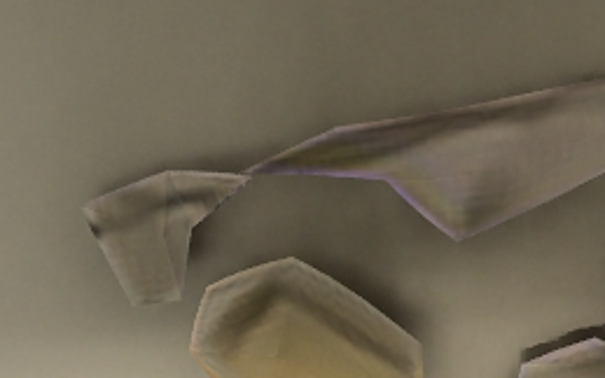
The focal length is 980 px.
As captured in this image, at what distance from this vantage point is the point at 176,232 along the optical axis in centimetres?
12.1

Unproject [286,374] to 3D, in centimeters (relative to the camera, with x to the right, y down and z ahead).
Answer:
(-0.2, 2.4, 12.9)

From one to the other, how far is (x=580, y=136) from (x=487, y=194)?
13 millimetres

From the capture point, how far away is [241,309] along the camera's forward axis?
0.128 m

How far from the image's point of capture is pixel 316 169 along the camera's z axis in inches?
4.76

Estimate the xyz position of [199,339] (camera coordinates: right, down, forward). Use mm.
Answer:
(-14, 20, 131)

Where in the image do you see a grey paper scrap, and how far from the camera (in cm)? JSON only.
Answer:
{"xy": [145, 246], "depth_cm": 12.1}

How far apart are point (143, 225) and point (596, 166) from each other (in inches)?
2.16

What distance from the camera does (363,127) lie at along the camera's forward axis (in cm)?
12.0

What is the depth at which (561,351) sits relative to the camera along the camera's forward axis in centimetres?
13.2

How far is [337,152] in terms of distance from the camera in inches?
4.74

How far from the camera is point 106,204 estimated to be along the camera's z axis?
0.121m

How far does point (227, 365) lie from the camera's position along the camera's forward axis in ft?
0.429

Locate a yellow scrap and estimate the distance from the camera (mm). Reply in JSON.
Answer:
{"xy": [258, 351], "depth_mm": 128}
